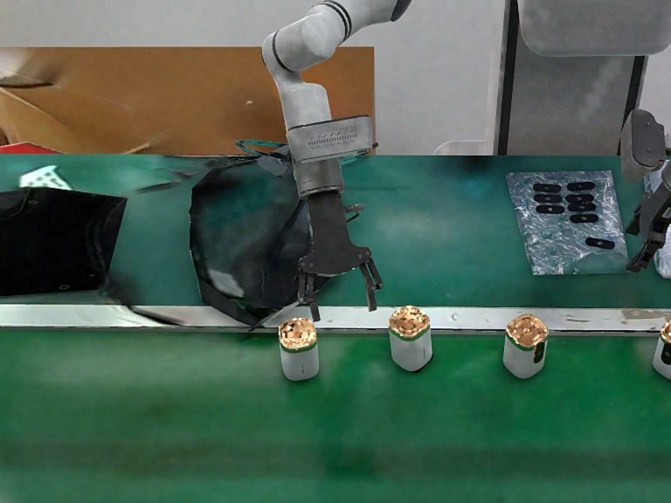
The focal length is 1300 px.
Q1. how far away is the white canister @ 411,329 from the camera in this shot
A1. 171 cm

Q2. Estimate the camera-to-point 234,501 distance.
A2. 164 cm

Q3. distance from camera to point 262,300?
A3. 179 cm

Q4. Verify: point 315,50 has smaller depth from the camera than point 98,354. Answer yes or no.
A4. yes

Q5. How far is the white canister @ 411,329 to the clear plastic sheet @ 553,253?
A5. 28 cm

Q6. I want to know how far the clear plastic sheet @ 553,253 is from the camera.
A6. 187 cm

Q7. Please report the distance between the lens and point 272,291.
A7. 180 cm

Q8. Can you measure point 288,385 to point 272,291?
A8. 14 cm

